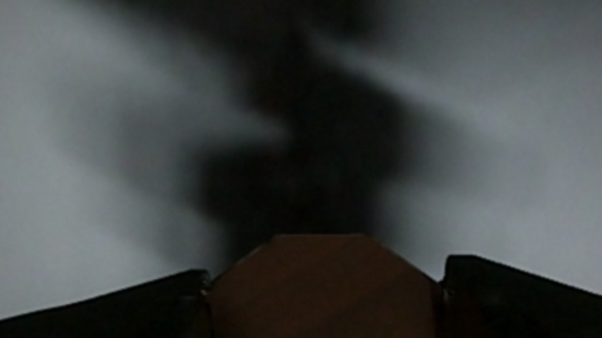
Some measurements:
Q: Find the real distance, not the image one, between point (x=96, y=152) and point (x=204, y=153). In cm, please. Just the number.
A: 1.2
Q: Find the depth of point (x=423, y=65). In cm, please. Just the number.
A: 13.2
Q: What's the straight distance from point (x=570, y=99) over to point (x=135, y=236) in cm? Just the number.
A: 5.0
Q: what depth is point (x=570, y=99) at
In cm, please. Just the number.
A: 13.4
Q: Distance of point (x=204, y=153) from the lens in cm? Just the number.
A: 13.7
